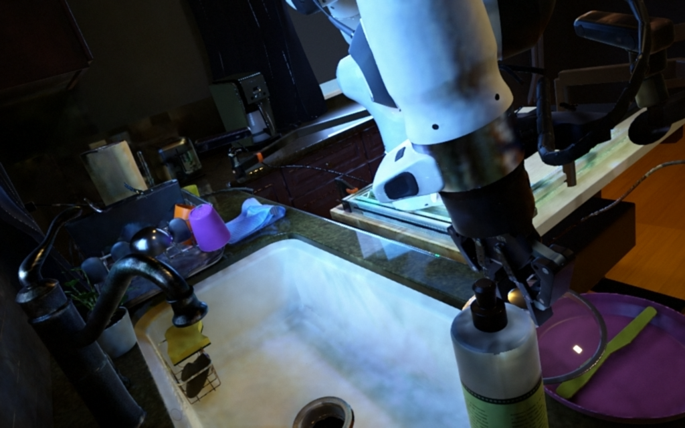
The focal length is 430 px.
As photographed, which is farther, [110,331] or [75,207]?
[110,331]

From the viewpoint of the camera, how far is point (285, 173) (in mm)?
1911

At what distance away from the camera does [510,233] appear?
1.213 ft

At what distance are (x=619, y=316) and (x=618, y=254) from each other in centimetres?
108.8

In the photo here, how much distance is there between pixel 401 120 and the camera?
0.984 m

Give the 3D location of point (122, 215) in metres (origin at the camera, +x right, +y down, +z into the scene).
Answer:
(-0.601, 0.003, 1.169)

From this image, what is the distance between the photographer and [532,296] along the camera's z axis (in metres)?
0.399

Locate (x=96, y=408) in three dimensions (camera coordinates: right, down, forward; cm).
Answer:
(-31.3, 24.8, 54.4)

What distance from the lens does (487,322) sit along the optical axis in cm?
30.3

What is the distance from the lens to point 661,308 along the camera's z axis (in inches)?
19.25

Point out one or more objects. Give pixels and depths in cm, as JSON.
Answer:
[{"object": "yellow sponge", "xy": [177, 337], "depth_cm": 87.1}, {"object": "toaster", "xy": [183, 167], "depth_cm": 185.6}, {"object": "water faucet", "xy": [59, 315], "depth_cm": 50.1}, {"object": "blue cloth", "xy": [250, 223], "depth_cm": 115.2}, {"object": "purple cup", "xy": [209, 223], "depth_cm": 92.1}]

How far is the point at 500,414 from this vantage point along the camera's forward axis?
1.030ft

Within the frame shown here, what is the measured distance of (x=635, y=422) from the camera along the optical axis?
0.386 meters

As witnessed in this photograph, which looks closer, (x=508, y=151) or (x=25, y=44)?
(x=508, y=151)

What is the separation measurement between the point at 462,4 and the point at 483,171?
119mm

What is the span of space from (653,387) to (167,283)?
0.483 metres

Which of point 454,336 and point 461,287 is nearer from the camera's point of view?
point 454,336

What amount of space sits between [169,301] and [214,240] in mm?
561
